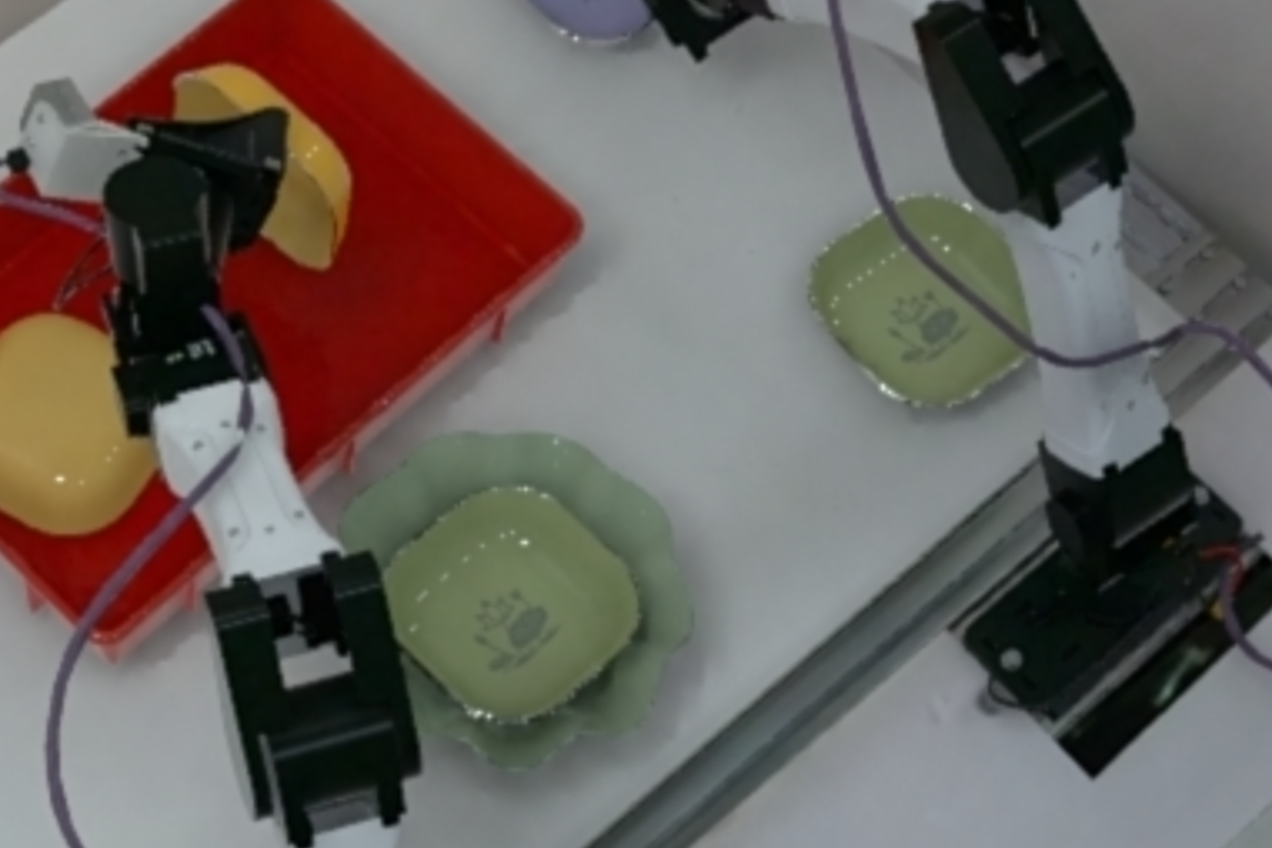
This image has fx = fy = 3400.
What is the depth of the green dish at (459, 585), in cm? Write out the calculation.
Physical size ≈ 14.1 cm
Opposite edges: (432, 524), (589, 681)
Size in the image = √((589 − 432)² + (681 − 524)²) = 222 px
Depth = focal length × physical size / size in the image = 3400 × 14.1 / 222 = 215.9 cm
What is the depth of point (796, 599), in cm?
217.5
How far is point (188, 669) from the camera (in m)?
2.14
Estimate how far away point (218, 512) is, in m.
1.79
